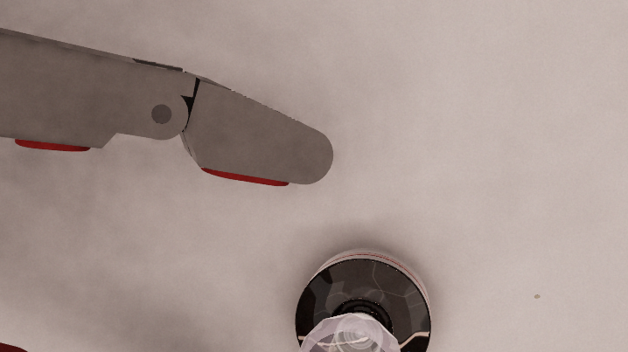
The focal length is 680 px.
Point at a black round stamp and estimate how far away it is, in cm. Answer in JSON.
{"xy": [368, 342], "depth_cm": 21.0}
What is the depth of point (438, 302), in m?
0.278
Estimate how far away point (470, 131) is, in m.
0.268
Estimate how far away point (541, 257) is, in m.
0.271
